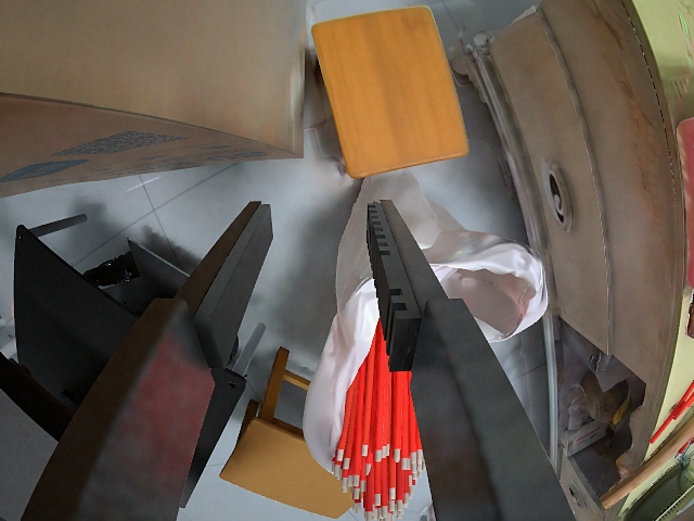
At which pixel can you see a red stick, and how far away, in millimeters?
[347, 410], 384 millimeters

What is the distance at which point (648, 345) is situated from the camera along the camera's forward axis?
320 millimetres

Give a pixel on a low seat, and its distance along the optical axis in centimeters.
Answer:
[266,440], 52.5 centimeters

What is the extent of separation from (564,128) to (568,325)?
0.421 meters

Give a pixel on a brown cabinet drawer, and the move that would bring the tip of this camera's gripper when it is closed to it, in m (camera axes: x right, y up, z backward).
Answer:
(567, 142), offset (0.331, 0.160, -0.280)

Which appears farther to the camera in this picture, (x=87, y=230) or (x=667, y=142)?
(x=87, y=230)

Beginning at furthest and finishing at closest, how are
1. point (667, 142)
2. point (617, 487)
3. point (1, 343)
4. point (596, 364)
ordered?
1. point (1, 343)
2. point (596, 364)
3. point (617, 487)
4. point (667, 142)

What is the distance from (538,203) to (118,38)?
647mm

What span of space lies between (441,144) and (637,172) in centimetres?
26.8

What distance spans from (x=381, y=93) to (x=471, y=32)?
404mm

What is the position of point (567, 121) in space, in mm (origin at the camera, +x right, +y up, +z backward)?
(311, 196, -355)

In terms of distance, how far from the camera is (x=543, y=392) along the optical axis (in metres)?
0.825

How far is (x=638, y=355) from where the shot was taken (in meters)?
0.350

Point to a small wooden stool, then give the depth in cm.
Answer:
(385, 66), 38.7 cm

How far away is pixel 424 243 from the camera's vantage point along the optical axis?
1.163 ft

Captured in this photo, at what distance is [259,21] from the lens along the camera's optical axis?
249 mm

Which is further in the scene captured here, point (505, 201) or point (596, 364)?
point (505, 201)

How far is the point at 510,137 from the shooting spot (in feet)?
1.695

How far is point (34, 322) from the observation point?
40.6cm

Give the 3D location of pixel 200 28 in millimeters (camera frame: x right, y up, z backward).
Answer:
(-86, 136, -143)

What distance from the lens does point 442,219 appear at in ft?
1.492
